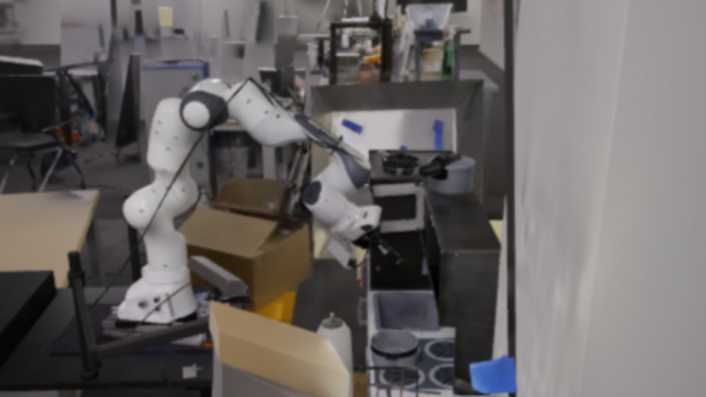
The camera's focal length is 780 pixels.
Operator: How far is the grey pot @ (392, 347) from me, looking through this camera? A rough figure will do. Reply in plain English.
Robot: From the viewpoint of this photo, the grey pot @ (392, 347) is 207 centimeters away.
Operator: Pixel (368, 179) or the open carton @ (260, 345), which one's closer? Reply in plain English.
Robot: Measured from the camera, the closer of the open carton @ (260, 345) and pixel (368, 179) is the open carton @ (260, 345).
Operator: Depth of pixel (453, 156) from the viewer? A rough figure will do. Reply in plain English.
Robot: The depth of pixel (453, 156) is 215 centimeters.
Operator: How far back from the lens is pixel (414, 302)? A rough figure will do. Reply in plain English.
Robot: Pixel (414, 302) sits 240 centimeters from the camera.
